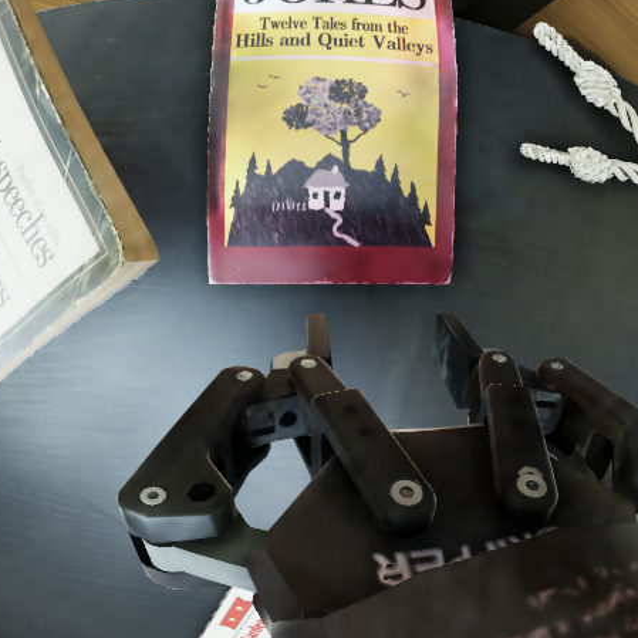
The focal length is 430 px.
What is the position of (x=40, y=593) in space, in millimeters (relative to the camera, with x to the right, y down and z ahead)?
(-218, 209, 240)

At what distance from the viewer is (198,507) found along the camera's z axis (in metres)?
0.072

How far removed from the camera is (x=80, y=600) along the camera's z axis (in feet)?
0.792

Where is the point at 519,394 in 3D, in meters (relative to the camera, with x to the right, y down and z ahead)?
(0.050, 0.018, 0.099)

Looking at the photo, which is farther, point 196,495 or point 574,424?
point 574,424

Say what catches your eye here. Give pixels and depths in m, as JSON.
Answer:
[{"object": "white rope", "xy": [580, 165], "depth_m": 0.175}]

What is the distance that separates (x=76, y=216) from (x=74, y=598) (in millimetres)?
306

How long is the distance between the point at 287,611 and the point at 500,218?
0.632 feet

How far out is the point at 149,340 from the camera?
0.200 metres

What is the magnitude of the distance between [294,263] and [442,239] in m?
0.064

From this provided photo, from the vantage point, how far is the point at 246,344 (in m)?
0.203

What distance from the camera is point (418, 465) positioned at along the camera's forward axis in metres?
0.087

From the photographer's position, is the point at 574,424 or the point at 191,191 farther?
the point at 191,191

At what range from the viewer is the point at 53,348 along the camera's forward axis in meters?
0.198

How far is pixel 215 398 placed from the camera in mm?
107

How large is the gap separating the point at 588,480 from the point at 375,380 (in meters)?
0.136

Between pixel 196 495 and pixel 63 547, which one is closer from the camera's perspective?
pixel 196 495

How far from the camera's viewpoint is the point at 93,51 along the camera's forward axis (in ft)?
0.540
